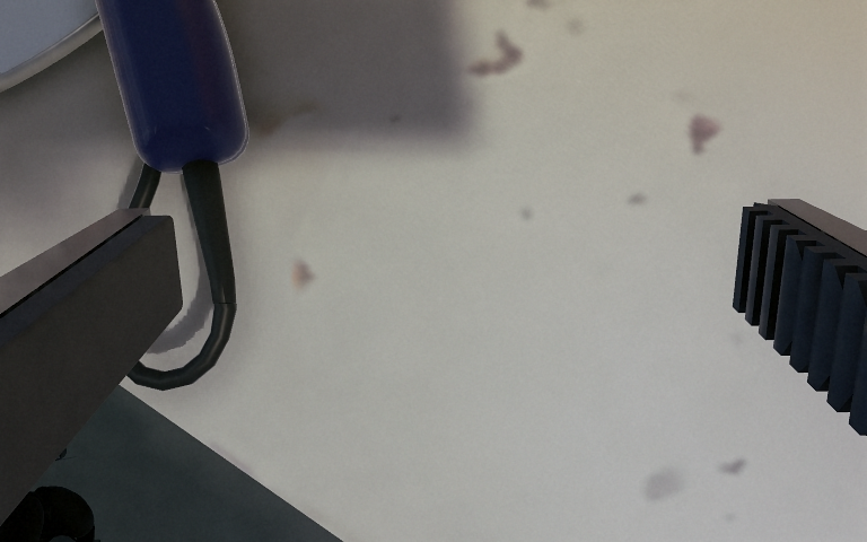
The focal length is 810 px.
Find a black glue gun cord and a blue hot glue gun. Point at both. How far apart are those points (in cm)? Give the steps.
Black glue gun cord: at (222, 287), depth ≈ 16.9 cm
Blue hot glue gun: at (182, 70), depth ≈ 16.8 cm
Difference in the image plane ≈ 4.6 cm
Depth difference = 16.9 - 16.8 = 0.1 cm
Total distance = √(difference in the image plane² + depth difference²) = √(4.6² + 0.1²) = 4.6 cm
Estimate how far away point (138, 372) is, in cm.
17.1
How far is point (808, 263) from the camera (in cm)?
7.5
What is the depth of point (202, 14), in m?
0.172
